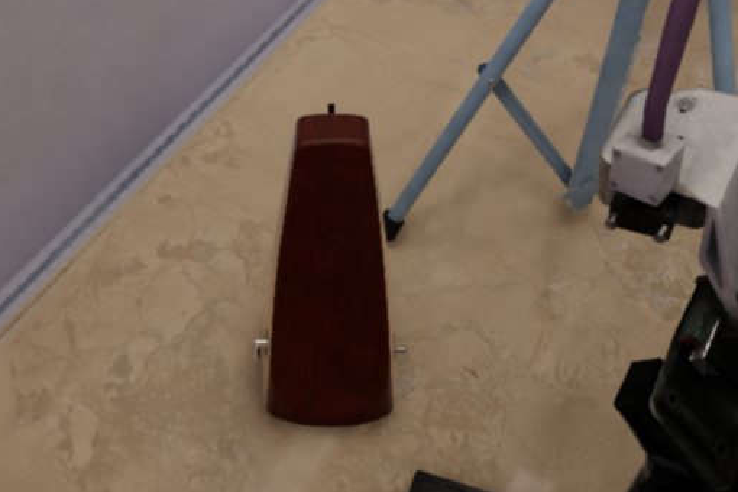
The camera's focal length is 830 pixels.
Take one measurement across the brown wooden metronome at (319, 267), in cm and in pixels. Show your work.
True size ≈ 7.5 cm
Edges: (269, 276), (388, 256)
Size in pixels = √((388 − 269)² + (276 − 256)²) = 121 px
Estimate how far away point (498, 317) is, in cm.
61.6
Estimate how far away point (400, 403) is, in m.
0.563
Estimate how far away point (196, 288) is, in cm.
63.7
